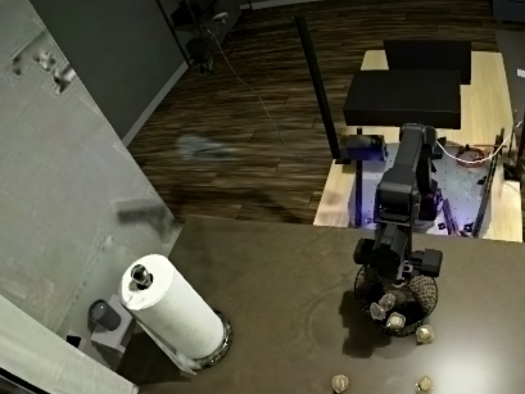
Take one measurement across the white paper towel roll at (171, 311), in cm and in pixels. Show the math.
Actual size: about 14.5 cm
Edge pixels: (148, 333), (194, 291)
Size in the image = sqrt((194 - 148)^2 + (333 - 291)^2) = 62 px
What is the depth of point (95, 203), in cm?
170.4
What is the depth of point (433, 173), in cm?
130.9
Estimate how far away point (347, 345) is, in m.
0.971
